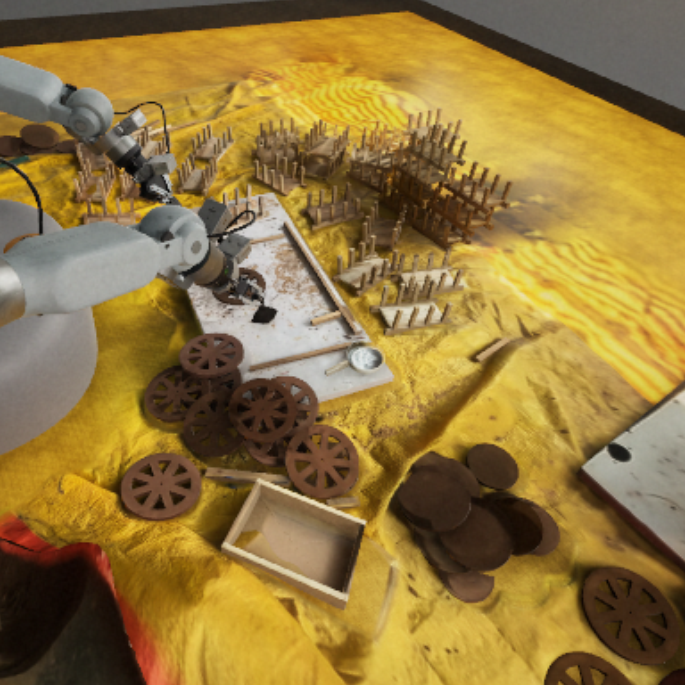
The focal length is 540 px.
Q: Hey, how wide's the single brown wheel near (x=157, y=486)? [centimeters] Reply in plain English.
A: Something like 13.1 centimeters.
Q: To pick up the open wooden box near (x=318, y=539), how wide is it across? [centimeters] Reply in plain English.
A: It measures about 12.9 centimeters.
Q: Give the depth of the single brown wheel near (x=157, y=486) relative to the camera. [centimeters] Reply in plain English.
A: 90.9 centimeters or so.
